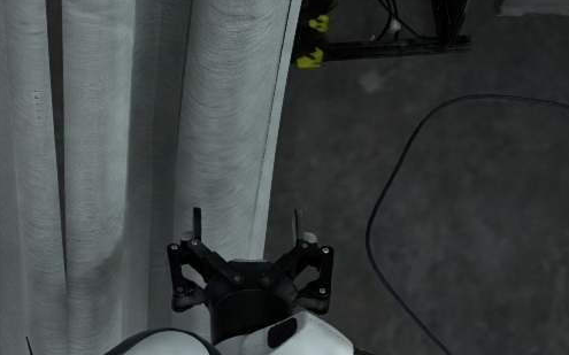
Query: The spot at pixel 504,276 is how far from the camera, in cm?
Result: The spot at pixel 504,276 sits 399 centimeters from the camera.
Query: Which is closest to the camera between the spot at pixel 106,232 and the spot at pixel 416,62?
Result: Checking the spot at pixel 106,232 against the spot at pixel 416,62, the one with less depth is the spot at pixel 106,232.
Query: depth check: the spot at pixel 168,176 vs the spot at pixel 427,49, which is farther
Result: In terms of distance to the camera, between the spot at pixel 168,176 and the spot at pixel 427,49 the larger belongs to the spot at pixel 427,49.
